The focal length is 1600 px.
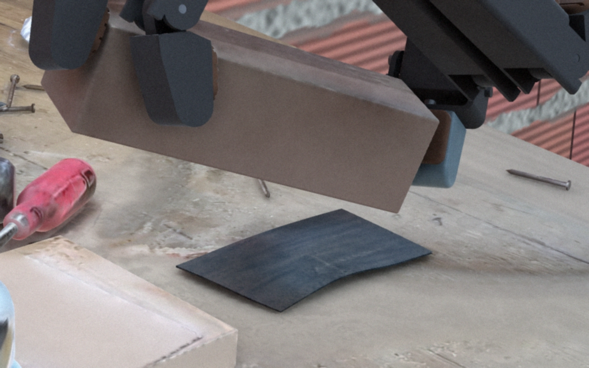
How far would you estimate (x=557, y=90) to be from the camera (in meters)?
2.219

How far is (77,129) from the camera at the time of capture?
1.502 feet

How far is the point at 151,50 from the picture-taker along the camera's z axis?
429mm

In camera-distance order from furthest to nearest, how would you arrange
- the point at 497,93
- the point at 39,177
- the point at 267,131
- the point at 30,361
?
the point at 497,93, the point at 39,177, the point at 30,361, the point at 267,131

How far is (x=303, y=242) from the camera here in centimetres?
80.3

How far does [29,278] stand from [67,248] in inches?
1.37

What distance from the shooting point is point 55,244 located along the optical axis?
2.453 ft

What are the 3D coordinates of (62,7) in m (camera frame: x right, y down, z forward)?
(-0.064, -0.048, 0.440)

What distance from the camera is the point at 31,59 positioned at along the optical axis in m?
0.455

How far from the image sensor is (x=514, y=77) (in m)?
0.444

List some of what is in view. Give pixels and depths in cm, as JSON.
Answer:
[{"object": "black sandpaper", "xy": [298, 253], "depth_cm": 79.1}, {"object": "stubby red screwdriver", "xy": [50, 191], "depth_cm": 79.3}, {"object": "nail", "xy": [565, 184], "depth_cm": 89.8}]

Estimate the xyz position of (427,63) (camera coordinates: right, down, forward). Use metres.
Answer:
(0.045, -0.041, 0.539)

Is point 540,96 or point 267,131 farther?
point 540,96

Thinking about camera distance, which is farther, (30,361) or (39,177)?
(39,177)

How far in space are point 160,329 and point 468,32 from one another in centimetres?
28.9

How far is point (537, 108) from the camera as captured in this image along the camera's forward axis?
2186 millimetres

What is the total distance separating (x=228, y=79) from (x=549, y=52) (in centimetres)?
9.8

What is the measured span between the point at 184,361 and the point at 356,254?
153 mm
